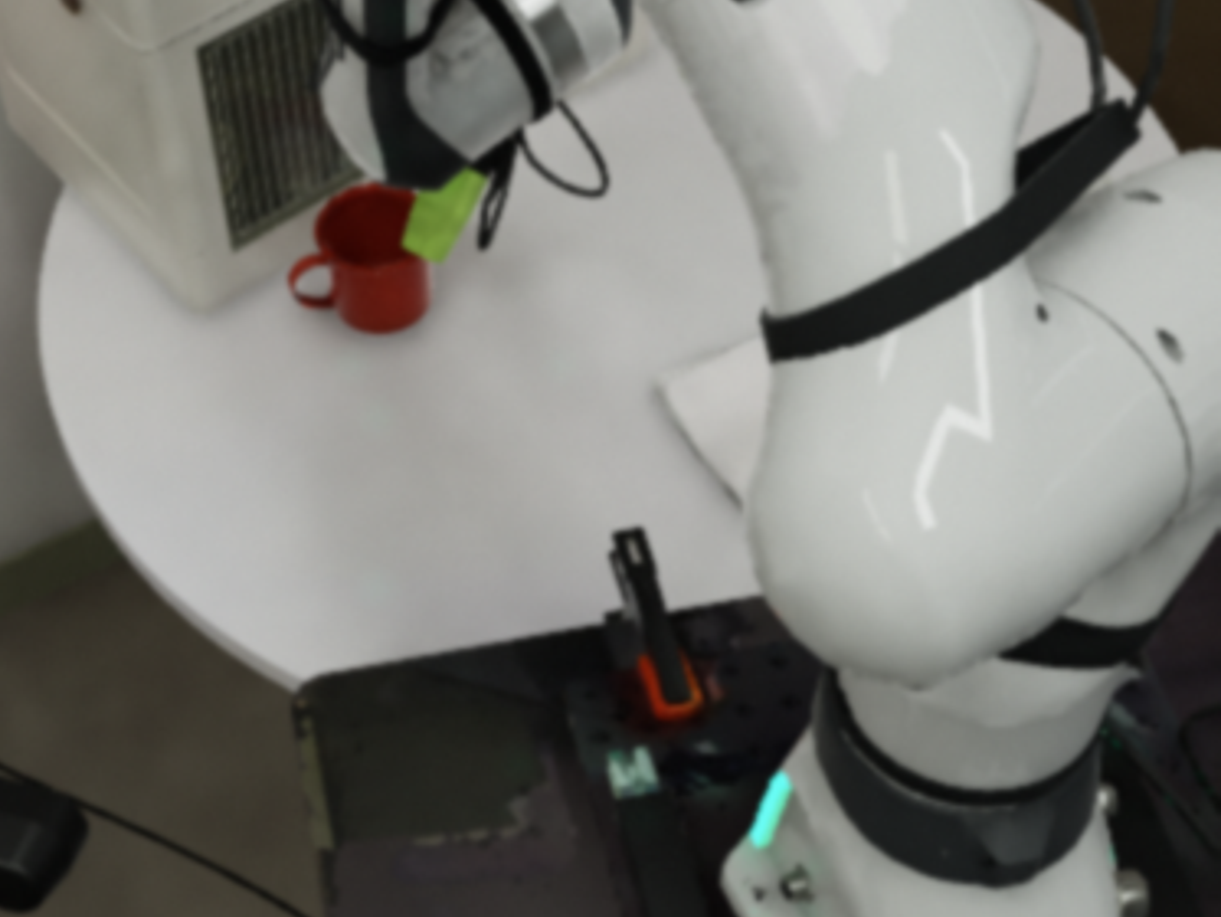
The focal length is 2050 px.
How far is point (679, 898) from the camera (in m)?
1.007
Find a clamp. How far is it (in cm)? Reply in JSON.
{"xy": [636, 571], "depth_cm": 111.1}
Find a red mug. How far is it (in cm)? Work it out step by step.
Location: (358, 283)
Endpoints: (360, 186), (360, 329)
Size in the image = 329 - 186 = 143 px
Actual size ≈ 10.8 cm
Distance = focal length · actual size / size in the image = 2050 · 10.8 / 143 = 154.8 cm
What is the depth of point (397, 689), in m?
1.127
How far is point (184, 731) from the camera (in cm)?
223.4
